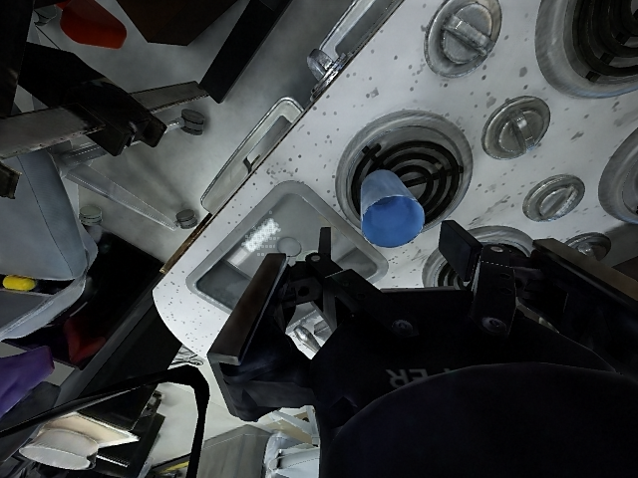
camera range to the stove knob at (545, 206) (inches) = 10
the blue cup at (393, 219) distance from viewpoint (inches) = 9
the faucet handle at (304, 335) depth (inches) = 15
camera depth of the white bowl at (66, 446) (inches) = 31
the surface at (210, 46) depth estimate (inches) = 26
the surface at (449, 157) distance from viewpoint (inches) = 9
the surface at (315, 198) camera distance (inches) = 11
